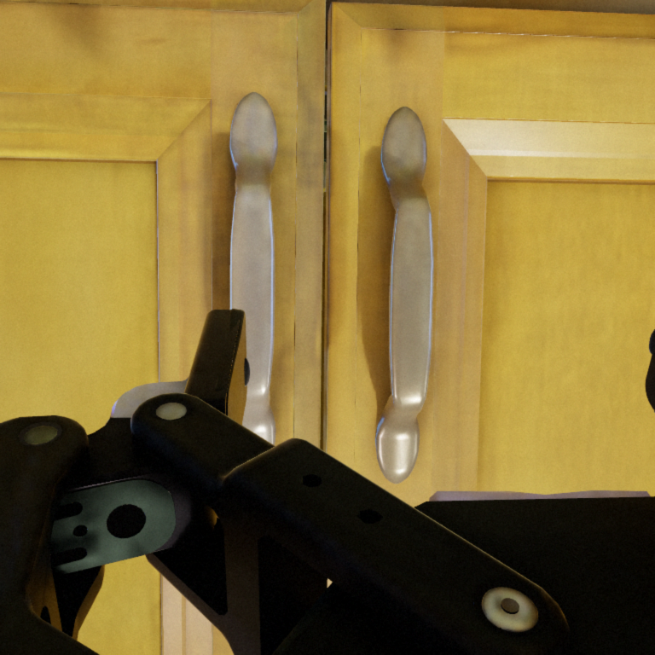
In this picture, how far from the camera is point (34,320) (centimeters)? No need to be exact. Answer: ~26 centimeters
How much does the wrist need to advance for the fingertips to be even with point (600,472) (centimeters)? No need to be exact. Answer: ~8 centimeters
Determine how far the end effector tips are from point (292,337). Use centimeters. No need to be exact. Answer: ~9 centimeters
Am I supposed to move up or down in my camera frame to point at point (600,472)? Answer: Down
In the left-right direction, how far is point (34,320) from the fingers (centimeters)? No need to be exact. Answer: Left 12 centimeters
Work out how far left or right point (600,472) is from the claw. Use centimeters. No need to be exact. Answer: Right 8 centimeters
